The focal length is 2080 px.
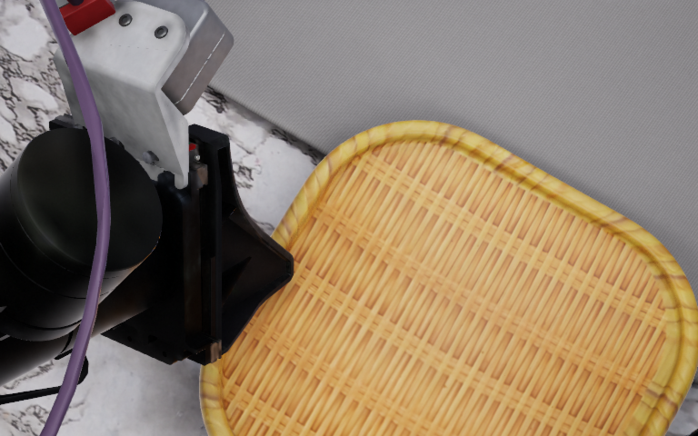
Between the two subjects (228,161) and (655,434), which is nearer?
(228,161)

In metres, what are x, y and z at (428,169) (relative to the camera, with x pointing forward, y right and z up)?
(0.981, 0.038, 0.023)

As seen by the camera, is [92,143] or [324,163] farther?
[324,163]

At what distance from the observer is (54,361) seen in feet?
3.27

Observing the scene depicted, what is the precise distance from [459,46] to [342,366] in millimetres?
188

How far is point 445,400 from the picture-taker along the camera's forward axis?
3.137 feet

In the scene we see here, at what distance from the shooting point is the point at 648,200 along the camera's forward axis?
1028mm

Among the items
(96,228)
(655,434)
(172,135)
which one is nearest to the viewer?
(96,228)

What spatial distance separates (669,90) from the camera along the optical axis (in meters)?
1.04

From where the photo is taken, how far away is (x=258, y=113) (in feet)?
3.34

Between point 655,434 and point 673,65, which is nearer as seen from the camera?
point 655,434

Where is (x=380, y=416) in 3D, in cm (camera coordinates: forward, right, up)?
(95.0, 1.4, -9.1)

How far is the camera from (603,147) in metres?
1.03

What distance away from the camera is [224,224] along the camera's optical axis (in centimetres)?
89.9

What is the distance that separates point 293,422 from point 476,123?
19.1 centimetres

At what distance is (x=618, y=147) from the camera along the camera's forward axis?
3.394ft

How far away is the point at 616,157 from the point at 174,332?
10.95 inches

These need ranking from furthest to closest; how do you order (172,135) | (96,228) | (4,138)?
(4,138), (172,135), (96,228)

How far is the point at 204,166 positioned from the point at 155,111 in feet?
0.13

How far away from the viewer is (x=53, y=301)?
0.74 meters

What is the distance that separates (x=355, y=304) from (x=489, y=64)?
0.513 feet

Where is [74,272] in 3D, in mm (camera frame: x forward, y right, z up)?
(728, -96, -19)

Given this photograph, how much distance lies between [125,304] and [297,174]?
8.22 inches
